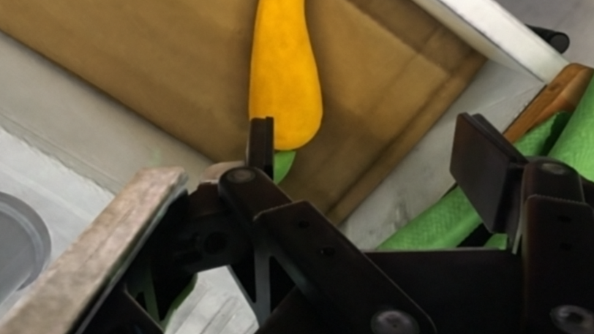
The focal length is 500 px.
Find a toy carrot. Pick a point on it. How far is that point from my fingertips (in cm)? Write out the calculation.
Where the fingertips would meet: at (361, 136), depth ≈ 16.8 cm
Toy carrot: at (276, 17), depth ≈ 25.4 cm
Ahead = object depth - fingertip depth = 25.4 - 16.8 = 8.6 cm
Right of the fingertips ≈ -2.7 cm
Down from the fingertips ≈ -6.5 cm
Total distance = √(ahead² + right² + down²) = √(8.6² + (-2.7)² + (-6.5)²) = 11.1 cm
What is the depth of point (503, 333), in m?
0.08
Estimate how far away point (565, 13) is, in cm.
74.3
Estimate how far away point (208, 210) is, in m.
0.12
